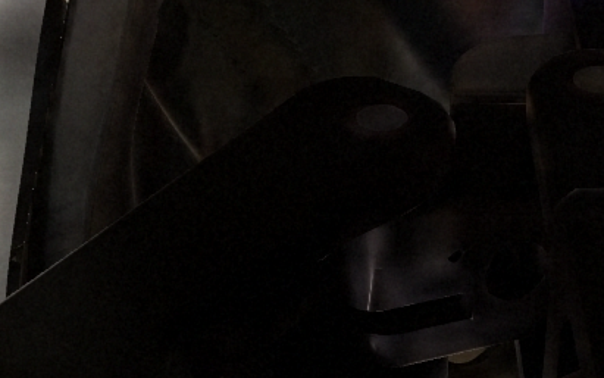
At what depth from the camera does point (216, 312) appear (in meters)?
0.102

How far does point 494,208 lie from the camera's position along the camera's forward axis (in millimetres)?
120

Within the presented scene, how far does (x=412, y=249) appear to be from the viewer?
0.120 m

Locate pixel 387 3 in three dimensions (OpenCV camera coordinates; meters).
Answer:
(0.011, -0.024, 0.200)

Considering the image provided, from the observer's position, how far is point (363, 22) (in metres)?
0.200

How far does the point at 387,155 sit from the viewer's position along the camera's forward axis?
0.376 ft

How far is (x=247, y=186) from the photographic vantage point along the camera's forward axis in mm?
112

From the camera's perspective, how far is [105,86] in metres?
0.134

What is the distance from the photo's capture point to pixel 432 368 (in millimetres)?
128

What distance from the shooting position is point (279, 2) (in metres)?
0.189
